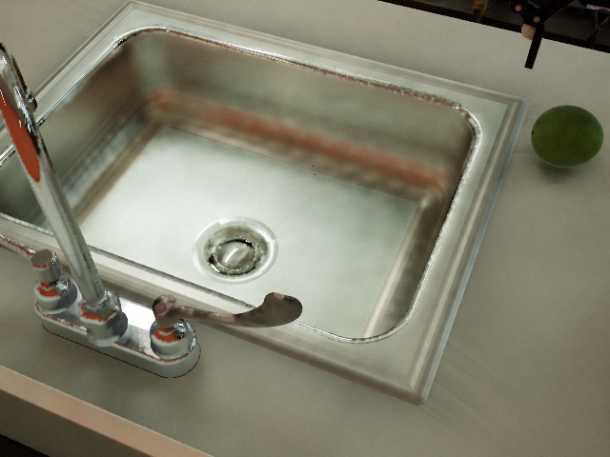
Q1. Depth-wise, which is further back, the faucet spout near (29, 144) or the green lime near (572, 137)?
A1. the green lime

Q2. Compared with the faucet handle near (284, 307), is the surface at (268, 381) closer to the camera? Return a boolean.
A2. false

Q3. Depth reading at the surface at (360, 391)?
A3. 52.3 cm

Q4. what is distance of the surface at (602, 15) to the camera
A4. 86.3 cm

